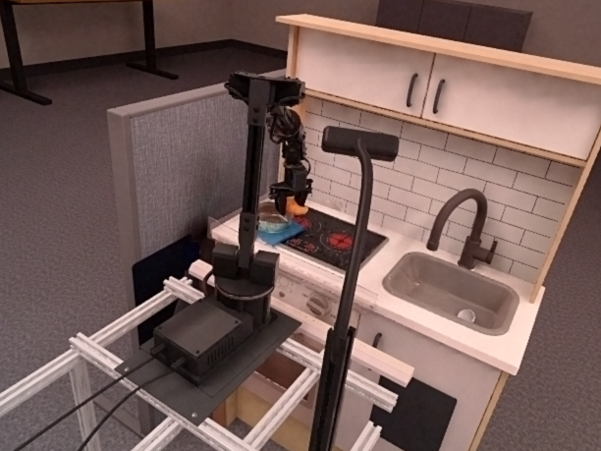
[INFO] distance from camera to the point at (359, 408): 104 cm
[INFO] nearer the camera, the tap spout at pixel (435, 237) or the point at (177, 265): the tap spout at pixel (435, 237)
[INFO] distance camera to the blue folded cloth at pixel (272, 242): 103 cm
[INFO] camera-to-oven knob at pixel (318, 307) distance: 97 cm
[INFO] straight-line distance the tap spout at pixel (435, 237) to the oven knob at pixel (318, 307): 27 cm
